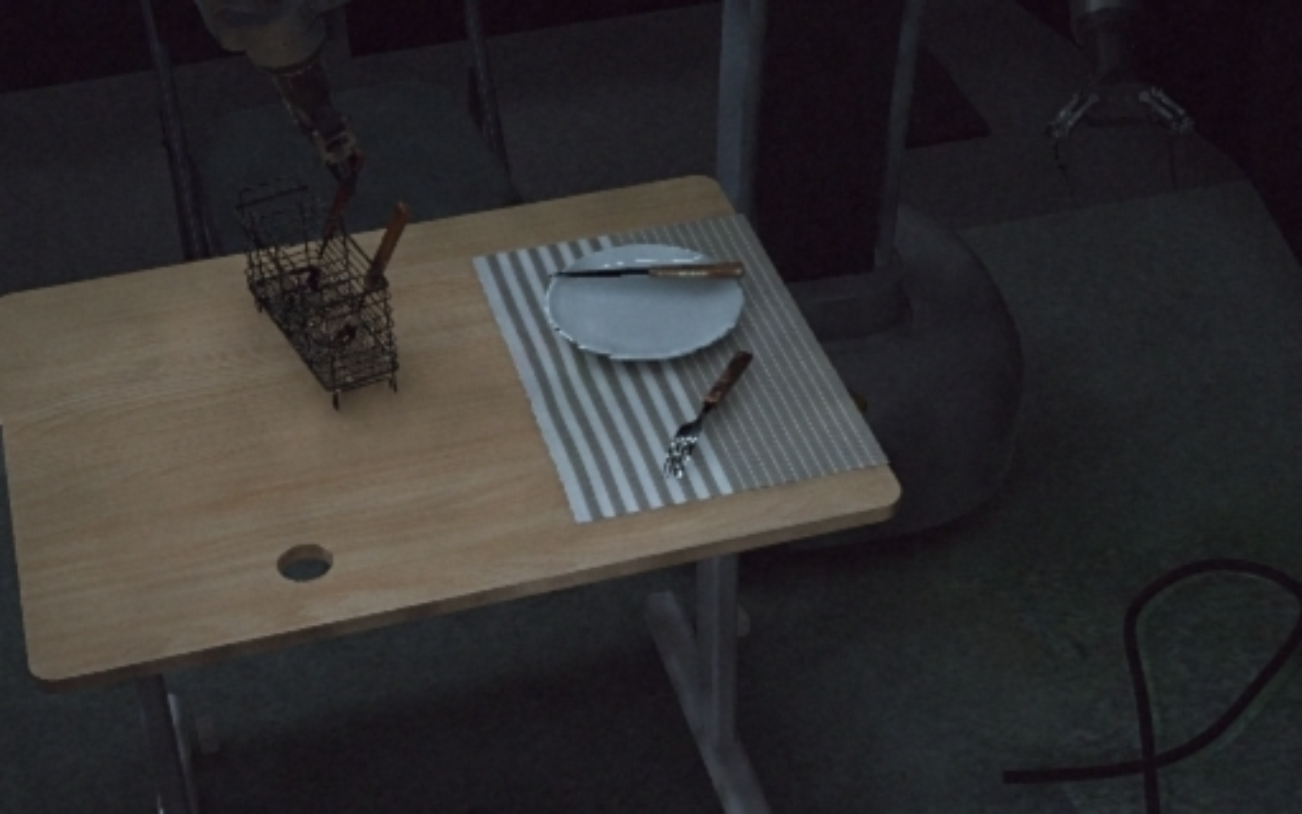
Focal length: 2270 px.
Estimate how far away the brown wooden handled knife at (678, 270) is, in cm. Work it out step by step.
Actual span ≈ 16.9 cm
Edges: (582, 270), (745, 270)
Span in the image = 745 - 582 = 163 px
Distance from the camera = focal length * actual span / span in the image = 2270 * 16.9 / 163 = 235.4 cm
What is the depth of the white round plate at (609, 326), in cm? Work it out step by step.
Actual span ≈ 19.3 cm
Edges: (549, 319), (740, 319)
Span in the image = 740 - 549 = 191 px
Distance from the camera = focal length * actual span / span in the image = 2270 * 19.3 / 191 = 229.4 cm
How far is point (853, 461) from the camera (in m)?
2.138
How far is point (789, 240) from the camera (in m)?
2.780
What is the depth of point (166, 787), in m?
2.413
